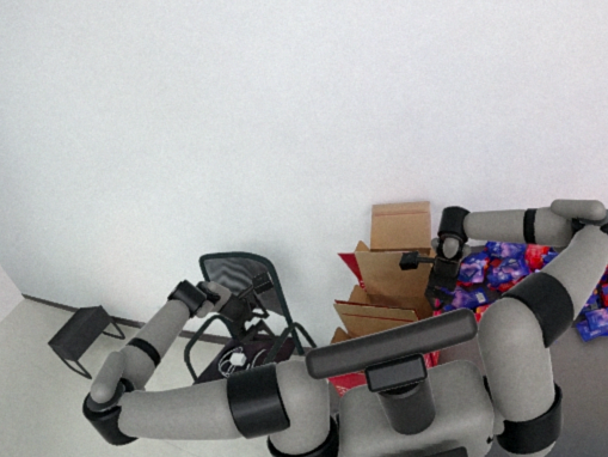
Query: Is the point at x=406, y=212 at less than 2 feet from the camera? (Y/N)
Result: N
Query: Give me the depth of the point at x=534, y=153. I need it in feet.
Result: 3.4
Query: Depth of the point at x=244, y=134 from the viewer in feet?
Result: 4.6
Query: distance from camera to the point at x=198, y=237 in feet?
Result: 6.3
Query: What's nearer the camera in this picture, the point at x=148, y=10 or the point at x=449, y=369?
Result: point at x=449, y=369
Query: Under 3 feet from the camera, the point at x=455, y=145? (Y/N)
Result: N
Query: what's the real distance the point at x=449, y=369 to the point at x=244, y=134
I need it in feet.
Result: 3.8
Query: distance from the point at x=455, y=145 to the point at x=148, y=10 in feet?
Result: 3.9
